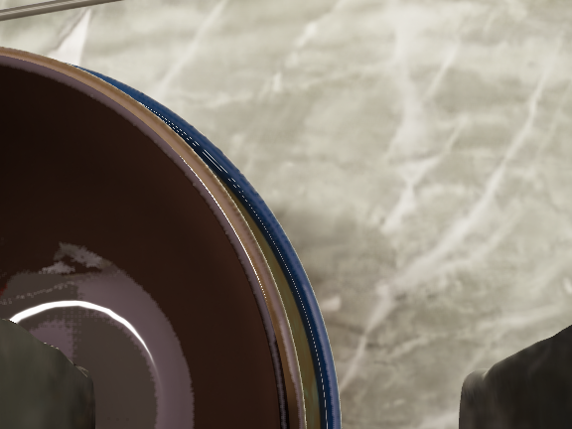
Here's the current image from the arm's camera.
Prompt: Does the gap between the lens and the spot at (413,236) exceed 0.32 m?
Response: Nope

